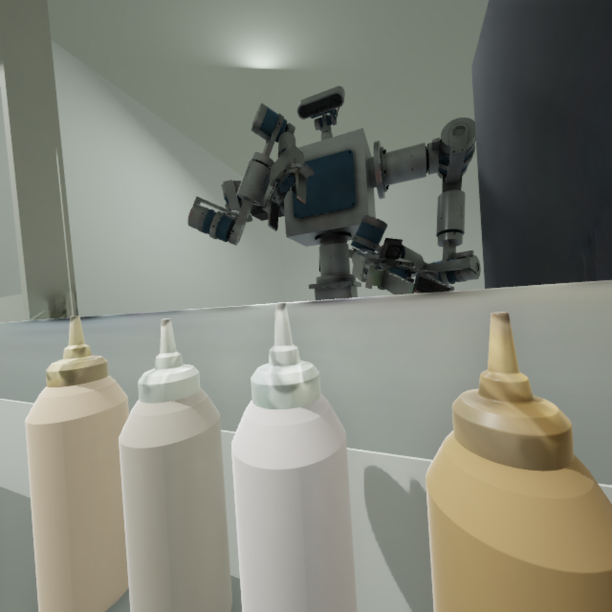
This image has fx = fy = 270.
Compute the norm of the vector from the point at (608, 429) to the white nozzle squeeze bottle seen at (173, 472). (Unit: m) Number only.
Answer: 0.210
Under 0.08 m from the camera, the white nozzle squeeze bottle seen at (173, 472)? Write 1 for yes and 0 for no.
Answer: 0
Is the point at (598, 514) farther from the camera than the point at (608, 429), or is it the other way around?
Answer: point at (608, 429)
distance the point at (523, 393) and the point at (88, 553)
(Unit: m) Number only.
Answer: 0.261
